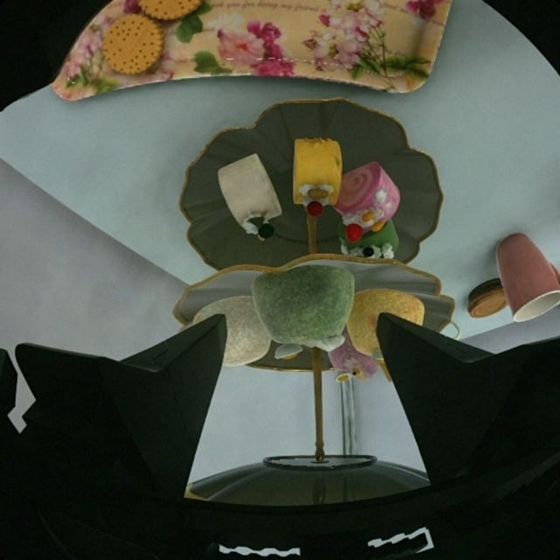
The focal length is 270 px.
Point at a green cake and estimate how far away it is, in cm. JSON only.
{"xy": [290, 311], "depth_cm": 12.3}
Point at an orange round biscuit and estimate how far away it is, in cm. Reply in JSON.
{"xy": [128, 48], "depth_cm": 11.8}
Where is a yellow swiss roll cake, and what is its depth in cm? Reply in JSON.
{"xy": [308, 180], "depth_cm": 18.6}
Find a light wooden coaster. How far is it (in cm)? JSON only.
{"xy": [491, 304], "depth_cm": 38.8}
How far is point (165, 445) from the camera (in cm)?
5.5
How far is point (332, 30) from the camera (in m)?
0.124
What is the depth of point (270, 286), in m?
0.127
